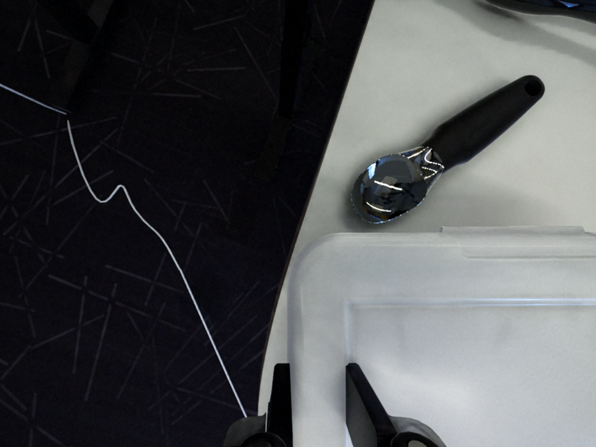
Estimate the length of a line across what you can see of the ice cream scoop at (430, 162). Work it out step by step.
Physical size: about 17.0 cm
Opposite edges: (354, 208), (541, 97)
Size in pixels = sqrt((541 - 354)^2 + (208 - 97)^2) = 217 px
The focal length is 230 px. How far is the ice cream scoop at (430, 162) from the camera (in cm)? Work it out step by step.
Distance = focal length * physical size / size in pixels = 230 * 17.0 / 217 = 18.0 cm
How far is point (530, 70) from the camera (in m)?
0.202
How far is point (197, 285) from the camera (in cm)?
89.8
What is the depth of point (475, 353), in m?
0.095
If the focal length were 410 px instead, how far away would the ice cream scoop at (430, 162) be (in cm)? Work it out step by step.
Distance = focal length * physical size / size in pixels = 410 * 17.0 / 217 = 32.1 cm
